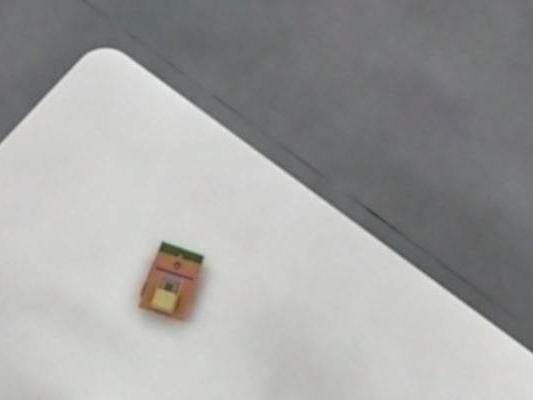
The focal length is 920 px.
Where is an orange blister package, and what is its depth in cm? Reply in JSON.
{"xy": [171, 296], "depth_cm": 105.7}
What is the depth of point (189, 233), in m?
1.106
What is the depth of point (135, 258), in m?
1.092
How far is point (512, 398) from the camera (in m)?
1.093
